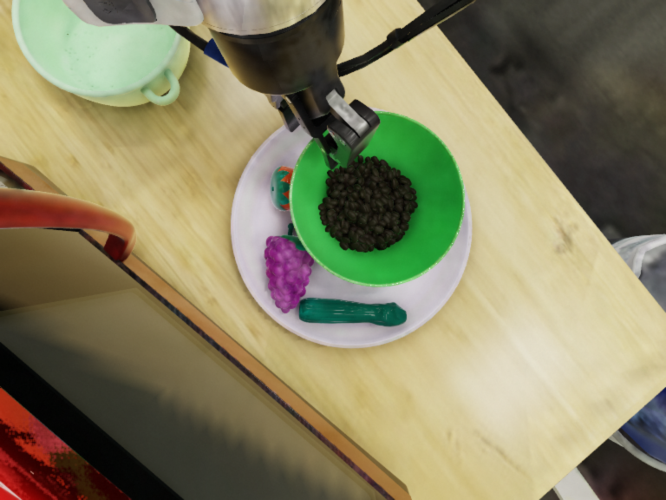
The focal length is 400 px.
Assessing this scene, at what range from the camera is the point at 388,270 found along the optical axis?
38.2 centimetres

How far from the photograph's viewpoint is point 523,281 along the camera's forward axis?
0.433 metres

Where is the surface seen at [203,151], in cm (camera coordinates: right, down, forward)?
(-13.8, -10.5, 42.2)

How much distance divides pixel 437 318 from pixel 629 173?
1270 millimetres

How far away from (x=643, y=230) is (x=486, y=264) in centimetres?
121.5

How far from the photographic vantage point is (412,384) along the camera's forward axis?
0.422 metres

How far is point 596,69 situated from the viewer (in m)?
1.311

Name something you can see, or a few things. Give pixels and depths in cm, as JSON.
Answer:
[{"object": "purple toy food", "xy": [285, 253], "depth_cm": 37.0}, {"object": "toy zucchini", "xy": [388, 319], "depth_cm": 39.7}, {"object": "bright green bowl", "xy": [424, 156], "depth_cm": 38.5}]

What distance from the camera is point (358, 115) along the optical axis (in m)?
0.255

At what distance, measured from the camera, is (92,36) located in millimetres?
418

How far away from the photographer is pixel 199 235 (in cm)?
41.8

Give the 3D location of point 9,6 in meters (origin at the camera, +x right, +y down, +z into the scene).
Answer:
(-0.340, -0.256, 0.418)

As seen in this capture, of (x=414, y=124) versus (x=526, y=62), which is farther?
(x=526, y=62)

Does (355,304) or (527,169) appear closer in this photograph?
(355,304)

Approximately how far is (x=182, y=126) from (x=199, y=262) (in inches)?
5.75

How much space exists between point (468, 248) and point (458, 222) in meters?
0.060

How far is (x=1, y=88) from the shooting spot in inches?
16.30

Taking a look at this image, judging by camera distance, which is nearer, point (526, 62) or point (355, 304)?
point (355, 304)
